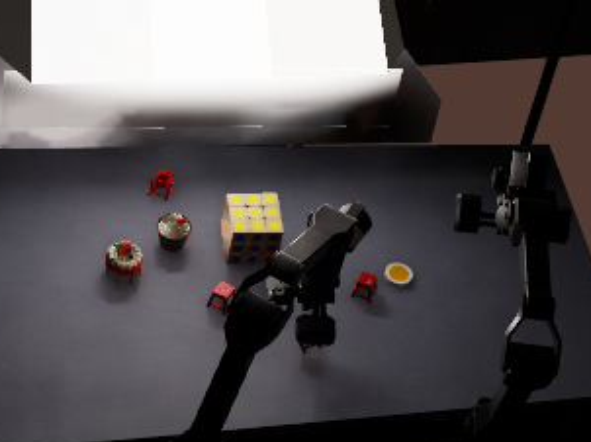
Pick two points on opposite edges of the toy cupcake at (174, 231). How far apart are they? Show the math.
Physical size: about 6.5 cm
Edges: (174, 213), (174, 252)
Size in pixels = 252 - 213 = 39 px
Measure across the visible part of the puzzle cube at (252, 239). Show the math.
Physical size: about 11.8 cm
Edges: (252, 194), (252, 264)
Size in pixels = 264 - 194 = 70 px
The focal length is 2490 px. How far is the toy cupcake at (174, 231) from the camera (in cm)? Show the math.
Distance = focal length * physical size / size in pixels = 2490 * 6.5 / 39 = 415.0 cm
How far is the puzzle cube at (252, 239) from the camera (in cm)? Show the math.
Distance = focal length * physical size / size in pixels = 2490 * 11.8 / 70 = 419.7 cm
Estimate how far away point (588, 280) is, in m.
4.319
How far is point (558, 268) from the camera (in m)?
4.325
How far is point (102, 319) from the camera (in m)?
4.095
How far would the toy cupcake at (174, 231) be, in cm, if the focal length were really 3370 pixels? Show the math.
Distance = focal length * physical size / size in pixels = 3370 * 6.5 / 39 = 561.7 cm
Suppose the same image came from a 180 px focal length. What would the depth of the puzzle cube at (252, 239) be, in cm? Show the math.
Distance = focal length * physical size / size in pixels = 180 * 11.8 / 70 = 30.3 cm
